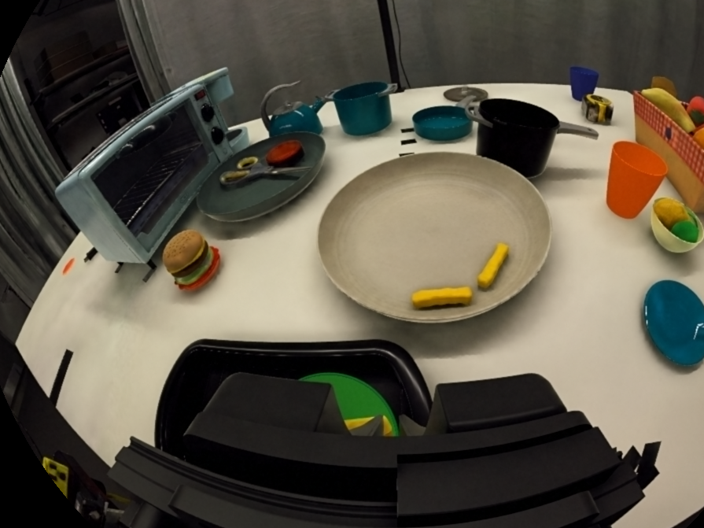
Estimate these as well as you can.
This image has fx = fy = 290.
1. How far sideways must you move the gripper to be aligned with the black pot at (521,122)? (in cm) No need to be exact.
About 20 centimetres to the right, I think.
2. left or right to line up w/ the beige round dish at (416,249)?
Should be right.
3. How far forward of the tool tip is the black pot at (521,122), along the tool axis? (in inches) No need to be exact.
About 13 inches, forward only.
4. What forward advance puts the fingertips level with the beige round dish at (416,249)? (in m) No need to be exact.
About 0.19 metres, forward only.
